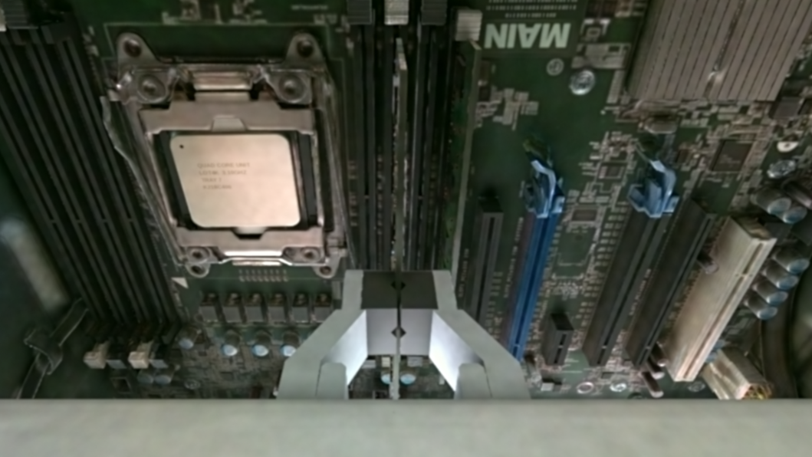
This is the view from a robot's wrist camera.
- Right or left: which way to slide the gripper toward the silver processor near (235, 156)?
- Left
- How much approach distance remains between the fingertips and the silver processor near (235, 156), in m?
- Approximately 0.039 meters
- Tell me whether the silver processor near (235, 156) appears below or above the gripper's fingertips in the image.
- Above
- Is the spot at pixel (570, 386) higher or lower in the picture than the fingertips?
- Lower
